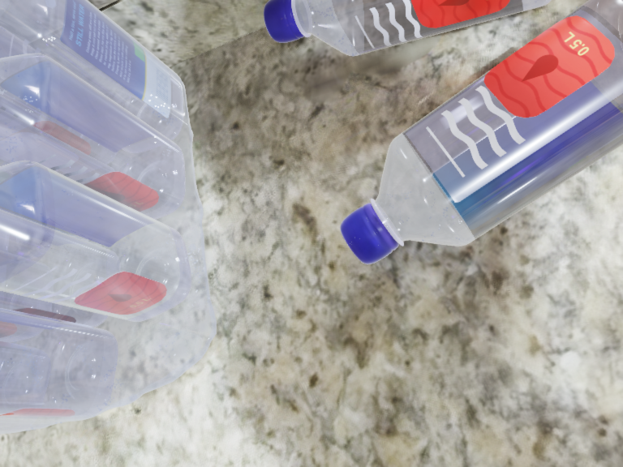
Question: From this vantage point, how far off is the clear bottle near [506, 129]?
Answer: 26.5 cm

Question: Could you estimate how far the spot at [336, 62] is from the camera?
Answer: 39.9 cm

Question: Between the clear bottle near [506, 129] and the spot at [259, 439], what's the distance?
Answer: 22.4 cm

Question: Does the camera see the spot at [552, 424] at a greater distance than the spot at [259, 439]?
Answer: No

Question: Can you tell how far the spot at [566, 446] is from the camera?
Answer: 27.0 cm

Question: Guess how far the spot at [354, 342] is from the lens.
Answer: 33.1 cm

